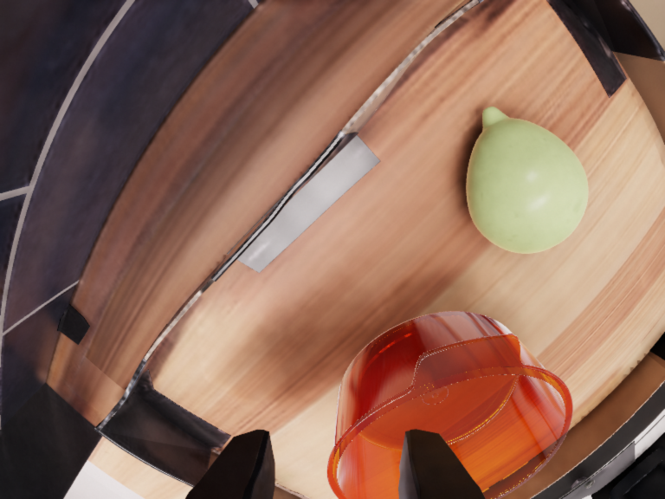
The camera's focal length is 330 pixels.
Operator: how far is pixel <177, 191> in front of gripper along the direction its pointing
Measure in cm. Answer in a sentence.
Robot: Moving straight along its axis, the tool tip reaches the level of pixel <177, 191> after 3.0 cm.
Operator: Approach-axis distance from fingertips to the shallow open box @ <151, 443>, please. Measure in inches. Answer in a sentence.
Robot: The gripper's remaining advance to be level with the shallow open box @ <151, 443> is 0.6 in.
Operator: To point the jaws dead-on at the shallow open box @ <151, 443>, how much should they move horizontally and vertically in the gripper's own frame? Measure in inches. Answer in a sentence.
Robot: To center the shallow open box @ <151, 443> on the tool axis, the gripper moves 3.4 in left and 1.2 in down.
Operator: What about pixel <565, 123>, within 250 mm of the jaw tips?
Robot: Yes
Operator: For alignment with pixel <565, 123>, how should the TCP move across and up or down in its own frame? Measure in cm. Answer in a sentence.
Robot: To center pixel <565, 123> on the tool axis, the gripper moves 8.0 cm right and 10.7 cm up.
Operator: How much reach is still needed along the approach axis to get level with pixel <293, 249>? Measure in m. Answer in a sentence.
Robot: In the pointing direction, the distance still to close between the jaws and pixel <293, 249> is 0.029 m.
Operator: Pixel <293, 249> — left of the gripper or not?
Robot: Yes
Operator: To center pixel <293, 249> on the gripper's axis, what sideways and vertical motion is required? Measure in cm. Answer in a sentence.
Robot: Aligning the claw with pixel <293, 249> in the end effector's frame takes 1.3 cm left and 6.0 cm up.
